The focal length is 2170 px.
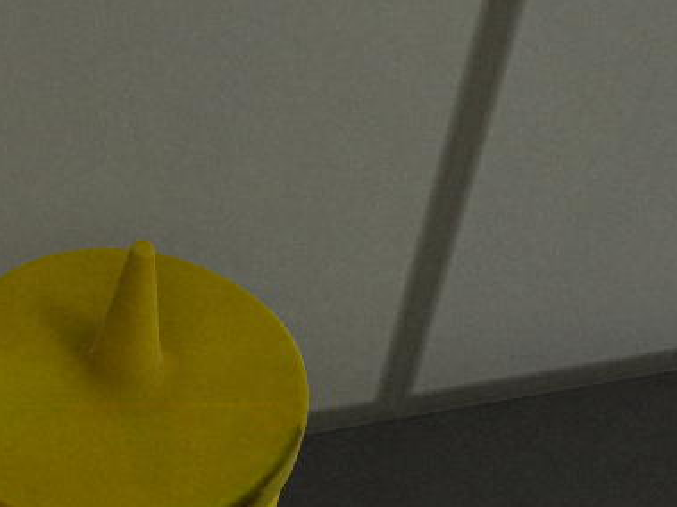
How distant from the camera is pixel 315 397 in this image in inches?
23.90

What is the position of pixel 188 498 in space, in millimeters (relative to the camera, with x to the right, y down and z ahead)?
(-30, 49, 427)

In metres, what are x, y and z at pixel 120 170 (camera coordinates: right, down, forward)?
(-0.052, -0.020, 0.515)

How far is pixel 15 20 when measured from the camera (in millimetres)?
471

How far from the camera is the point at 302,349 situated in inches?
23.20

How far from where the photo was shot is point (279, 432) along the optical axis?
444 millimetres

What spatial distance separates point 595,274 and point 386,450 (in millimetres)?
77

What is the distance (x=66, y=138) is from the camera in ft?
1.645

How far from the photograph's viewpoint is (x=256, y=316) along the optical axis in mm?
466

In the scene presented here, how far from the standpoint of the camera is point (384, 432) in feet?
2.026

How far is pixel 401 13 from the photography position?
51.1 centimetres

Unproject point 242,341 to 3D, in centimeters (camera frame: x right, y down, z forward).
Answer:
(-2.0, 1.9, 45.9)

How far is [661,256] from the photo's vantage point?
617 mm
